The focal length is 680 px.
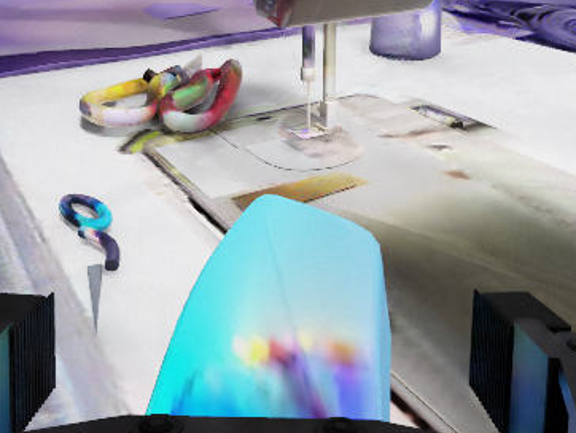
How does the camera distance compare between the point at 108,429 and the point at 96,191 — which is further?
the point at 96,191

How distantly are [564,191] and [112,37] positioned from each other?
40.9cm

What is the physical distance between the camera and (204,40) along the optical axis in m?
0.610

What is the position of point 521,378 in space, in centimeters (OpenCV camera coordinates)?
(3.2, 2.2, 9.6)

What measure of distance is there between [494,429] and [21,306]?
0.480 feet

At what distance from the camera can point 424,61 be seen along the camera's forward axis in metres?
0.567

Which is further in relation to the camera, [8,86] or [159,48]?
[159,48]

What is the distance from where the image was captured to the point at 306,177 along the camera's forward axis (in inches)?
14.07

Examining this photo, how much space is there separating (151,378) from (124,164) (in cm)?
18.0

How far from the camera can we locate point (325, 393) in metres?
0.158

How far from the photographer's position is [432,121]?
17.00 inches

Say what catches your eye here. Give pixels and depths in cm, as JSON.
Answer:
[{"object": "scissors", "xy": [229, 75], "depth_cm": 44.4}]

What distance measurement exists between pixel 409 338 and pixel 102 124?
25.7 cm

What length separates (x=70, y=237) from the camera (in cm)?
30.4

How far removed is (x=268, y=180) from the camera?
35.4 centimetres

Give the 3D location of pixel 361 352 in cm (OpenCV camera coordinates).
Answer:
(1.7, 3.2, 16.4)

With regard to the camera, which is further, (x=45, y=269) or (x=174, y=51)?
(x=174, y=51)

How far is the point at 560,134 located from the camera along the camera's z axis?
0.411 m
